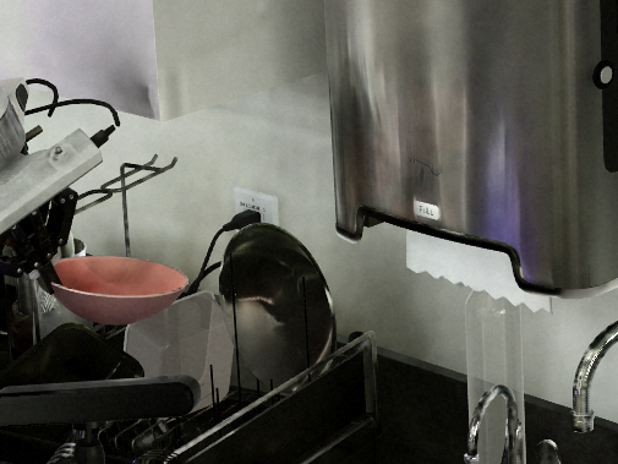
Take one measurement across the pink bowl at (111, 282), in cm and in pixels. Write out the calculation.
Physical span ≈ 12.9 cm
Edge pixels: (51, 284), (178, 296)
Span in the image = √((178 − 51)² + (296 − 284)²) = 128 px
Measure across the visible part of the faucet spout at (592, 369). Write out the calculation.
Physical span ≈ 10.2 cm
Edge pixels: (575, 432), (604, 329)
Span in the image = √((604 − 575)² + (432 − 329)²) = 107 px
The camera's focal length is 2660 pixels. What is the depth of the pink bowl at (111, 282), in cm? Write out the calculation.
Depth = focal length × physical span / span in the image = 2660 × 12.9 / 128 = 268.1 cm
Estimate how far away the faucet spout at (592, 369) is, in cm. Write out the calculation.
Depth = focal length × physical span / span in the image = 2660 × 10.2 / 107 = 253.6 cm
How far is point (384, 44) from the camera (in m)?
2.586
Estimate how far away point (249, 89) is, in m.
2.750
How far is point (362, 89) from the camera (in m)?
2.632
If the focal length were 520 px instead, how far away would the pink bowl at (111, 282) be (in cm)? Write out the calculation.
Depth = focal length × physical span / span in the image = 520 × 12.9 / 128 = 52.4 cm
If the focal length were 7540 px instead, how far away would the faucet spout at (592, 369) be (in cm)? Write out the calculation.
Depth = focal length × physical span / span in the image = 7540 × 10.2 / 107 = 718.8 cm
